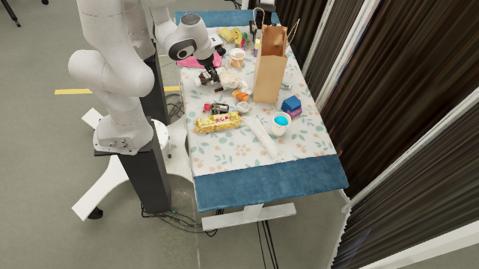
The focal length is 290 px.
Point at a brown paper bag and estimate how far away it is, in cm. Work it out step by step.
Pixel: (272, 39)
Edge pixels: (252, 102), (273, 26)
Size in the image = √((273 - 252)² + (102 - 26)²) = 79 px
Physical size ≈ 33.3 cm
Depth = focal length × physical size / size in the image = 290 × 33.3 / 79 = 122.2 cm
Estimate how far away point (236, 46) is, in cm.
152.1
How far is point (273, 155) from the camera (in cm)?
113.3
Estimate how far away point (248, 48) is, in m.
1.52
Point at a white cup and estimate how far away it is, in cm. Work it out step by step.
Pixel: (276, 131)
Edge pixels: (281, 112), (281, 135)
Size in the image = 135 - 112 = 23 px
Physical size ≈ 9.6 cm
Depth = focal length × physical size / size in the image = 290 × 9.6 / 23 = 121.0 cm
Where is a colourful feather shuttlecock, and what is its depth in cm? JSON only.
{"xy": [237, 33], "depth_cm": 152.5}
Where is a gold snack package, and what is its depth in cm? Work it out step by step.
Pixel: (227, 122)
Edge pixels: (194, 126), (240, 118)
Size in the image = √((240 - 194)² + (126 - 118)²) = 47 px
Physical size ≈ 19.2 cm
Depth = focal length × physical size / size in the image = 290 × 19.2 / 47 = 118.5 cm
